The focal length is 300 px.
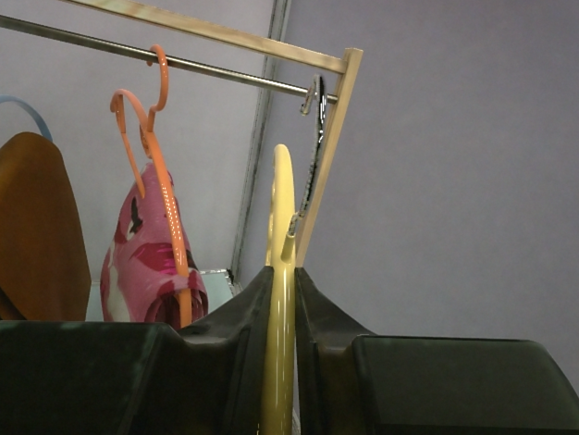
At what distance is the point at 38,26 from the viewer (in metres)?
0.253

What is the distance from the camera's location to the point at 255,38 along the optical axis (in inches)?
11.20

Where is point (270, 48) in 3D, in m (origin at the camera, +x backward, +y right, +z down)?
(-0.290, -0.019, -0.166)

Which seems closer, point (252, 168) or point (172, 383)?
point (172, 383)

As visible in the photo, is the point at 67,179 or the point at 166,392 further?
the point at 67,179

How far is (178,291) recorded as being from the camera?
283 millimetres

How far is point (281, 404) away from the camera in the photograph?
10.6cm

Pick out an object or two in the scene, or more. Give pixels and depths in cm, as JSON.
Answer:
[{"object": "orange hanger", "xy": [117, 102], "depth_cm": 45.9}, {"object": "wooden clothes rack", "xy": [135, 10], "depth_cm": 25.8}, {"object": "blue hanger", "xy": [34, 114], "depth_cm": 41.4}, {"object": "yellow hanger", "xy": [278, 329], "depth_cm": 11.9}]

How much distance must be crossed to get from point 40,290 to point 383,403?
0.384 m

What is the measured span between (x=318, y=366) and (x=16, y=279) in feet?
1.050

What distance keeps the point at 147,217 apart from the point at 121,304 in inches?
4.06

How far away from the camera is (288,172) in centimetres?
19.2

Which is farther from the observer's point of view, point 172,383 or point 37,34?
point 37,34

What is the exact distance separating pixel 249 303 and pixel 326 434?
1.80 inches

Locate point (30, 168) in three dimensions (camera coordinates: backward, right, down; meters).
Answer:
(-0.351, -0.309, -0.058)

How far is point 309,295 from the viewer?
10.1cm

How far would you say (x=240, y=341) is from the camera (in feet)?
0.224

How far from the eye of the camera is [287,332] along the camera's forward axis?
119 millimetres
